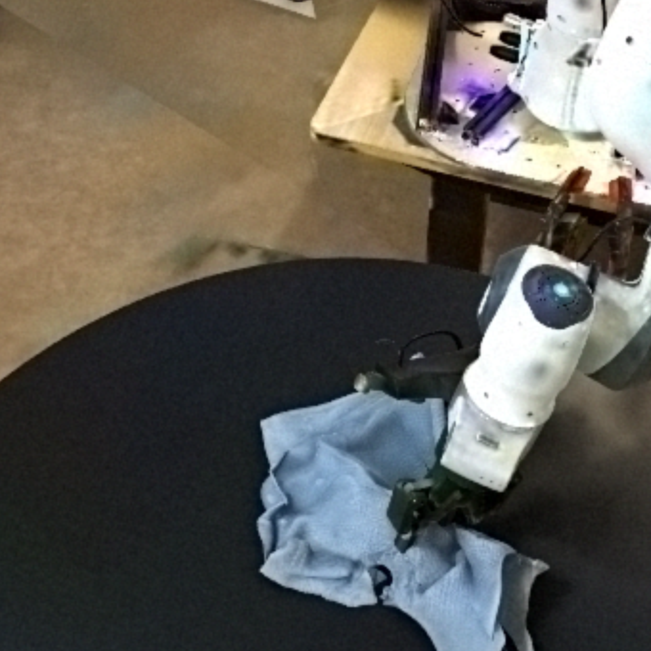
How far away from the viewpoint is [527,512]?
1.494 metres

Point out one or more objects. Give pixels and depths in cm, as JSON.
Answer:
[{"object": "light blue cloth", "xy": [339, 548], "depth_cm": 144.2}]

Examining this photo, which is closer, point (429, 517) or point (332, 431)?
point (429, 517)

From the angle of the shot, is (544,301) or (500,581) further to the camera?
(500,581)

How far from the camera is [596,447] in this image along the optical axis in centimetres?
154.6

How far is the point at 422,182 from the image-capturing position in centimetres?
286.4

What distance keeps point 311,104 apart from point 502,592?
70.99 inches

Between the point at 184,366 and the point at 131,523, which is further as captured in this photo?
the point at 184,366

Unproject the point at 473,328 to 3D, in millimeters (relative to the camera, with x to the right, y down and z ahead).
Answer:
(180, 3, 1657)

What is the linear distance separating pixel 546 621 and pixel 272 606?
28.0cm

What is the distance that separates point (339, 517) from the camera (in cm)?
145.3

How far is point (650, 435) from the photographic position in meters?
1.556

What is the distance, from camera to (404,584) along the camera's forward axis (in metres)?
1.416

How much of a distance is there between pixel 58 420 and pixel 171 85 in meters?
1.627

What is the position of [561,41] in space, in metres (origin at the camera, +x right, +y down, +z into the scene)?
(0.296, -0.356, 1.692)

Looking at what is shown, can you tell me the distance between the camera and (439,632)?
54.60 inches

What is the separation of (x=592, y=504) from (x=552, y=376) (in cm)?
32.4

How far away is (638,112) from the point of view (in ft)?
3.931
